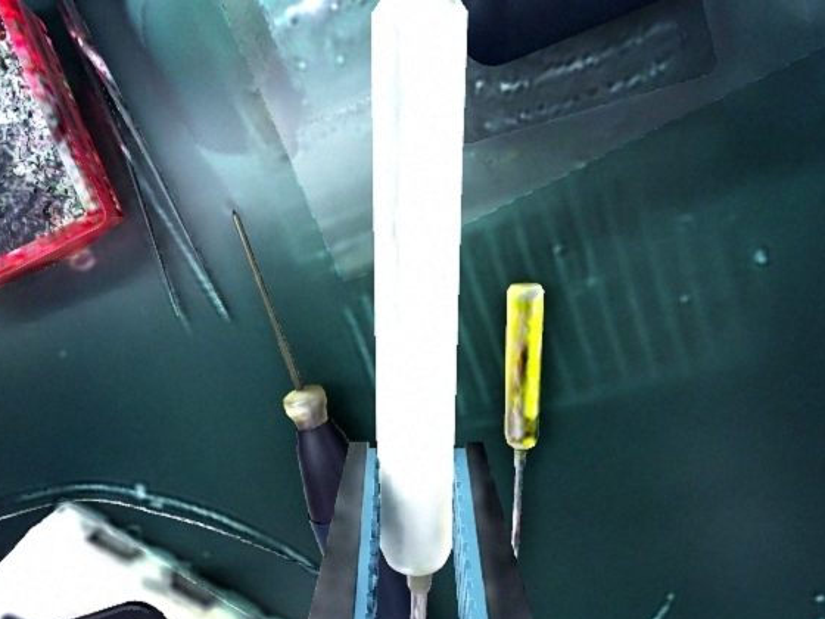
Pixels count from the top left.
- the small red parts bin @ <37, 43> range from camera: 21 cm
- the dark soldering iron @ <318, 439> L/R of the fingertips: left
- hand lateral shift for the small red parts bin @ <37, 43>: left by 15 cm
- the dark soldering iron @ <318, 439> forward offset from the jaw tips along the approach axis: 7 cm
